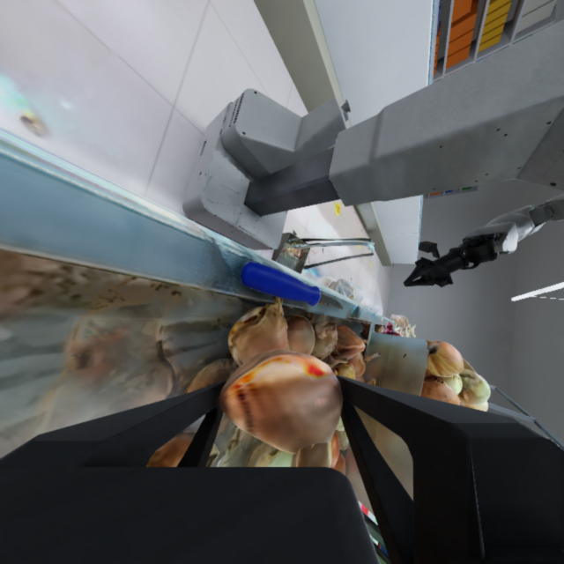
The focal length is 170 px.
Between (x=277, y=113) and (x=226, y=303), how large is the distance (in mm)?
839

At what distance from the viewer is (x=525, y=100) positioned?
27.2 cm

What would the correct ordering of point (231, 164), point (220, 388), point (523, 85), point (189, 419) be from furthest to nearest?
point (231, 164) > point (523, 85) > point (220, 388) > point (189, 419)

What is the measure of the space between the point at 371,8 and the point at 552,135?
1548 millimetres

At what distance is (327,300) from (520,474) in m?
0.255

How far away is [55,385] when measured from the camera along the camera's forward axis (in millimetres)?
118

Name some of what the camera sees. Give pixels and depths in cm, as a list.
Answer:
- onion (295,398): 7.6 cm
- container (285,258): 145.8 cm
- blue handled knife (263,283): 15.4 cm

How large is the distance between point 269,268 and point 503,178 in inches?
24.33

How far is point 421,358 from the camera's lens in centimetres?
48.6

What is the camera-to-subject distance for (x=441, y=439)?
38 mm

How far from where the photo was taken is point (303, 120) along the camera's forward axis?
0.689 meters

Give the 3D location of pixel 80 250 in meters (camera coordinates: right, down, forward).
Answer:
(-0.099, -0.015, 0.081)

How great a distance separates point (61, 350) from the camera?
4.67 inches

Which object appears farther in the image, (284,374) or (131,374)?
(131,374)

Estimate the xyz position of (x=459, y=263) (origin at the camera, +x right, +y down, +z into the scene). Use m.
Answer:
(0.531, -0.057, 0.495)

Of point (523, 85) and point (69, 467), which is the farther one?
point (523, 85)

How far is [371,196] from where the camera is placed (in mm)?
538

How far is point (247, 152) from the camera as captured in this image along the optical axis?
0.678 m
